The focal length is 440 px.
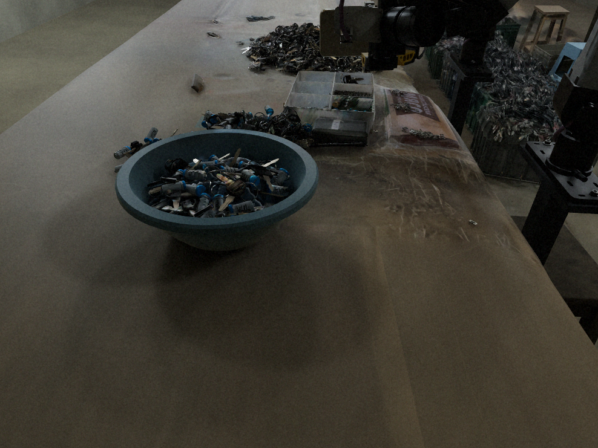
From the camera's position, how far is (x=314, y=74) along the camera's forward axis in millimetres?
1059

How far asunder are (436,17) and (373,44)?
12.7 centimetres

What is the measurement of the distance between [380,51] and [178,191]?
43.3 cm

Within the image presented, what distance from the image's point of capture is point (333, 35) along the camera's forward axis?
0.867 m

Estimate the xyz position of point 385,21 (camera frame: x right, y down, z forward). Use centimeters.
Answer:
(14.0, -32.7, 71.1)

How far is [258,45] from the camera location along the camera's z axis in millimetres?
1304

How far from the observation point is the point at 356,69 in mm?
1232

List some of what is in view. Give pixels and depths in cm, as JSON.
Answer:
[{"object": "flat printed rectangle", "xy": [427, 117], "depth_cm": 93.1}, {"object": "locks", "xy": [171, 180], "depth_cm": 55.5}]

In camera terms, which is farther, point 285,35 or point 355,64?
point 285,35

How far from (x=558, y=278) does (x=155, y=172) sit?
0.965 m

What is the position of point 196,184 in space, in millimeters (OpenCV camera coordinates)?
(-133, -52, 571)

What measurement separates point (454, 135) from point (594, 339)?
672 mm

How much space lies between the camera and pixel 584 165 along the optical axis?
2.285 feet

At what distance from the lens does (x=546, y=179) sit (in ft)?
2.370

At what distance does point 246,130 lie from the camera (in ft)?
2.211

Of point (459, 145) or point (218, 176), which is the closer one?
point (218, 176)

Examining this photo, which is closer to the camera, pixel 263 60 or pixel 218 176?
pixel 218 176

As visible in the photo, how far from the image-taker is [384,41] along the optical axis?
2.443ft
